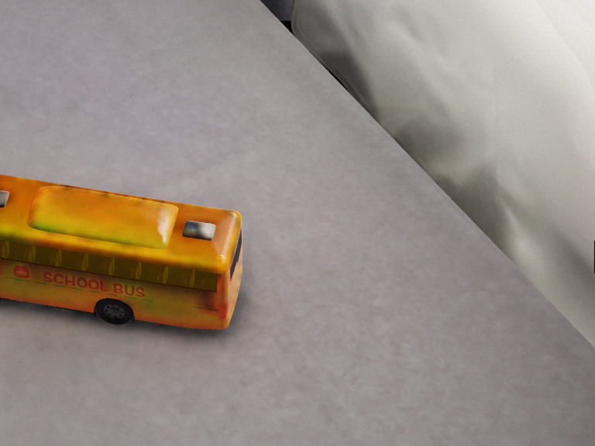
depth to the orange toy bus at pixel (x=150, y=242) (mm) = 960
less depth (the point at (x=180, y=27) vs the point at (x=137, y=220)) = point at (x=137, y=220)
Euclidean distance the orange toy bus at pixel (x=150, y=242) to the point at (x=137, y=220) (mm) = 15
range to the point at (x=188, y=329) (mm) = 997
